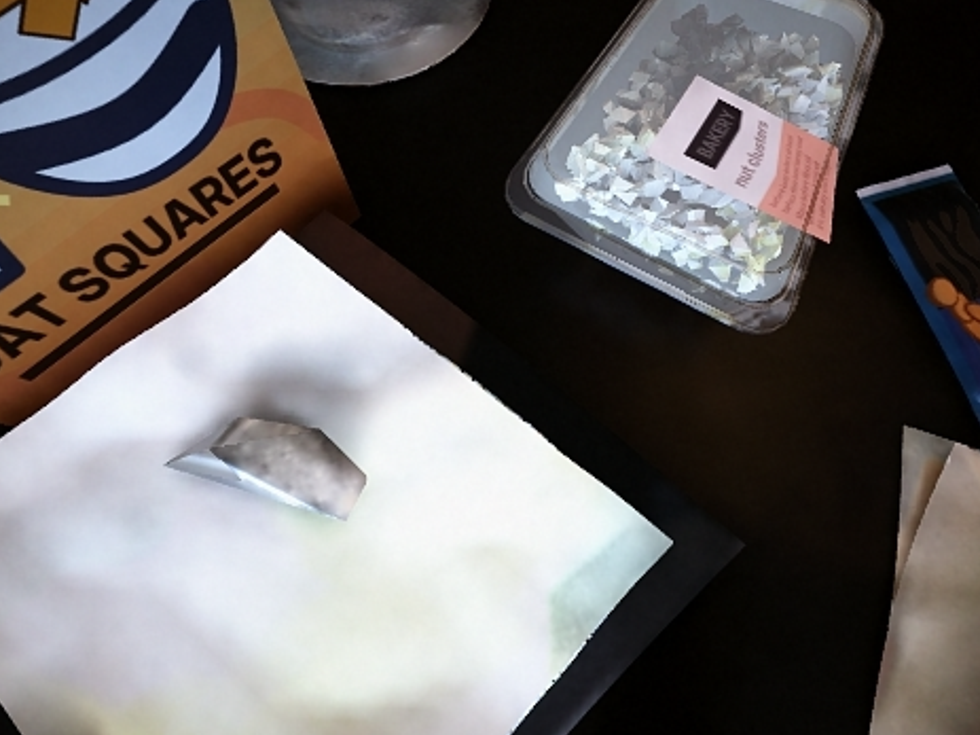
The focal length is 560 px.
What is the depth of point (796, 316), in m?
0.287
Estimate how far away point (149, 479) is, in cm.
20.2
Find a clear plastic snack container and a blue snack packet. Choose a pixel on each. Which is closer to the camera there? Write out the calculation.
Clear plastic snack container: pixel (773, 87), depth ≈ 24.2 cm
Blue snack packet: pixel (957, 267), depth ≈ 27.2 cm
Compare the depths: 24.2 < 27.2
Closer to the camera: clear plastic snack container
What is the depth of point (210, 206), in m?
0.237
